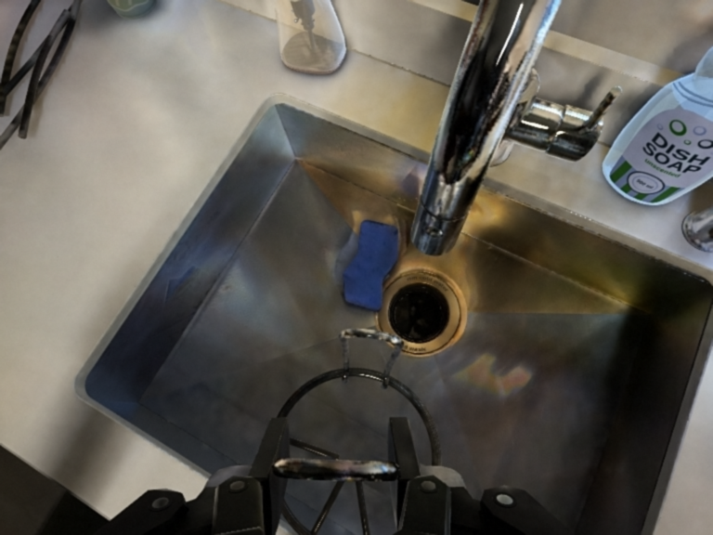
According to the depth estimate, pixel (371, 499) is 58.4 centimeters from the camera.
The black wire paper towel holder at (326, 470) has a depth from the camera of 12.4 centimeters.
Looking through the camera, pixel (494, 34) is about 17.1 centimeters away.
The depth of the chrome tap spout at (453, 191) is 22.5 centimeters.
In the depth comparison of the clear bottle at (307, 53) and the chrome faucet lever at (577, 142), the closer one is the chrome faucet lever.
